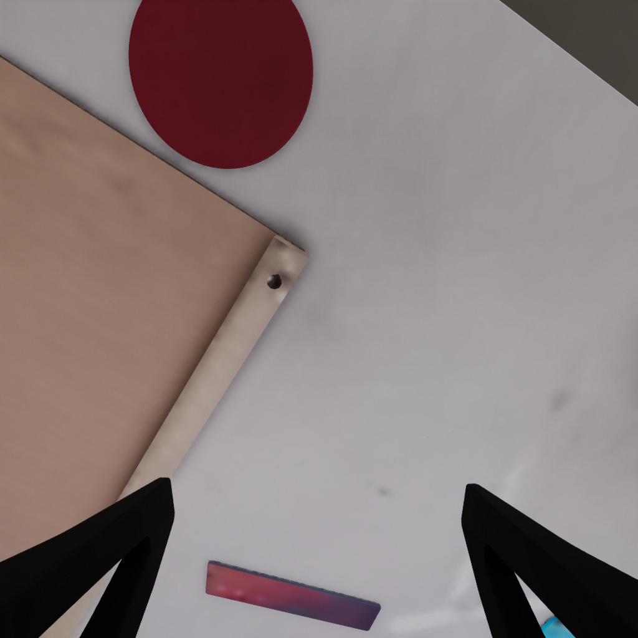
Prompt: What's the depth to the red round coaster at (220, 86)?
Options: 7.4 inches | 11.2 inches
Response: 7.4 inches

Prompt: Is the flat rectangular strip at (257, 590) out past 6 inches from the camera?
Options: No | Yes
Response: Yes

Prompt: the depth at the spot at (9, 283)?
Options: 5.2 inches | 8.5 inches | 3.2 inches
Response: 8.5 inches

Prompt: What's the camera's distance to the spot at (149, 349)?
Options: 14.9 inches | 8.9 inches
Response: 8.9 inches

